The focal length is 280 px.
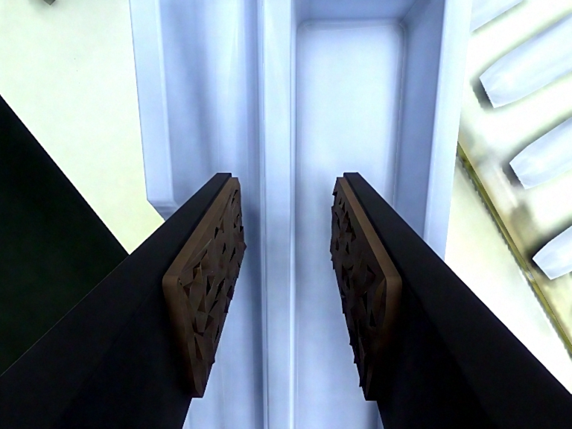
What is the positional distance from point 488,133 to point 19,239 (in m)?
1.430

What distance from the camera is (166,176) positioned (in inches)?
3.28

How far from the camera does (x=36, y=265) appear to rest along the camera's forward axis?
106.1cm

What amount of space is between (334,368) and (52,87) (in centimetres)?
32.5

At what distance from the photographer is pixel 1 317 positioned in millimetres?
1099

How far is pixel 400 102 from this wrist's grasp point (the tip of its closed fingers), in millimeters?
60

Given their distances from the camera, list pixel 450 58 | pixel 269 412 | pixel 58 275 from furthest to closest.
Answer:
pixel 58 275 > pixel 269 412 > pixel 450 58

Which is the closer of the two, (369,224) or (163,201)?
(369,224)

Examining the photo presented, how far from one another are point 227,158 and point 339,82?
4.9cm

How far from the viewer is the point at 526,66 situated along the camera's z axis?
0.673 ft

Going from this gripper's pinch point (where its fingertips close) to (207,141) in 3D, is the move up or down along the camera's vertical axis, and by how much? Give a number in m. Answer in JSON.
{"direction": "up", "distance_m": 0.027}

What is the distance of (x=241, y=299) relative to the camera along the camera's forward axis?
0.380 feet

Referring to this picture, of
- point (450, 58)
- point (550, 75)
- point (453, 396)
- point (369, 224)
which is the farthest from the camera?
point (550, 75)

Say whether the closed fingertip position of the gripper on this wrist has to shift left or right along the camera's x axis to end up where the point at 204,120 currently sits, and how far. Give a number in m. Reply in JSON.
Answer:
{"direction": "left", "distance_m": 0.030}

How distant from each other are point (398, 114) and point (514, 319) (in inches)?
11.99

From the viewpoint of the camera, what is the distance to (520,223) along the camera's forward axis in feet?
0.835

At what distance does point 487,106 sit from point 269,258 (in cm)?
25.4

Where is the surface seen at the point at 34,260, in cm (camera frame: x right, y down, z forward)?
(-95.4, 17.4, 105.7)

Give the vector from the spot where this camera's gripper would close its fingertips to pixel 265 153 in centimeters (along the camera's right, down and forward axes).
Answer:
(-0.6, -1.9, 0.0)

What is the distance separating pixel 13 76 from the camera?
0.253 metres

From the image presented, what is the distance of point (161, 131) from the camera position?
81 millimetres

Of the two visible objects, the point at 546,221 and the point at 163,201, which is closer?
the point at 163,201

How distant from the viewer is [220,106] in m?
0.102

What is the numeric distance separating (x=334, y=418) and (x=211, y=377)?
59 mm

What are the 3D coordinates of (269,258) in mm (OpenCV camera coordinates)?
(-5, 14, 87)

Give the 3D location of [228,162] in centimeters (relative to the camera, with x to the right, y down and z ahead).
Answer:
(-2.2, -2.0, 10.6)

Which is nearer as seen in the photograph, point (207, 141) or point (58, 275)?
point (207, 141)
